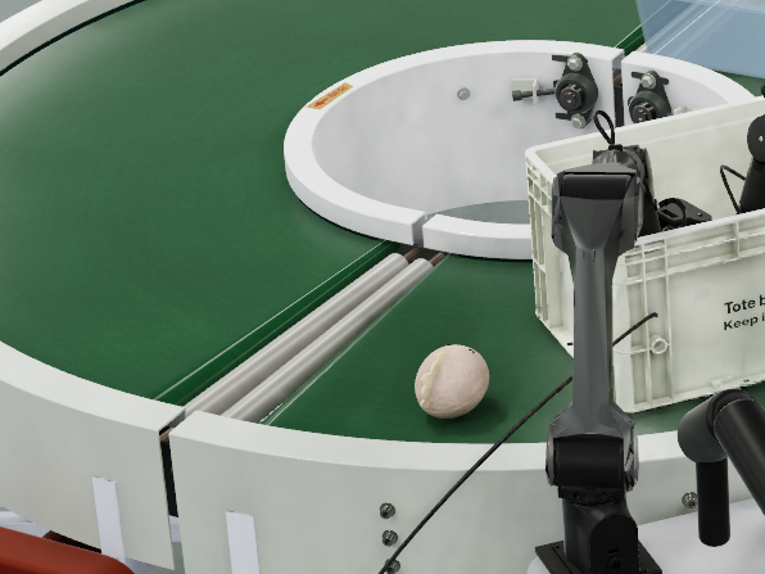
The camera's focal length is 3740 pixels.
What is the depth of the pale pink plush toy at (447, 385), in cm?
445.0
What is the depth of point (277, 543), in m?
4.353
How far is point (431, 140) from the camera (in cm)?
530.9
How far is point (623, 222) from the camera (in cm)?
407.4
